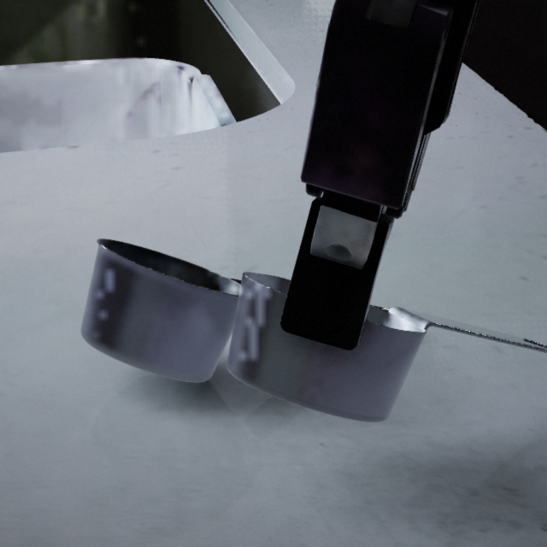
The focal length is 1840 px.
The spot at (121, 197) is how far from the camera? Answer in cm.
81.8 centimeters.
Can you estimate how far the metal measuring cup at (186, 310) is from the spot at (121, 197)? Answer in cm.
24.0 centimeters.
Checking: how far is the metal measuring cup at (186, 310) from my camera right now? Answer in cm.
58.6 centimeters.
I need to know: is the spot at (173, 429) nearer the camera than the spot at (197, 103) is? Yes or no?
Yes.
What is the depth value of the spot at (223, 355)? Answer in cm.
63.7 centimeters.
Give me the depth of the spot at (380, 391). Answer in cm.
51.3 centimeters.
the depth at the spot at (514, 475)? Answer in cm.
53.8 centimeters.
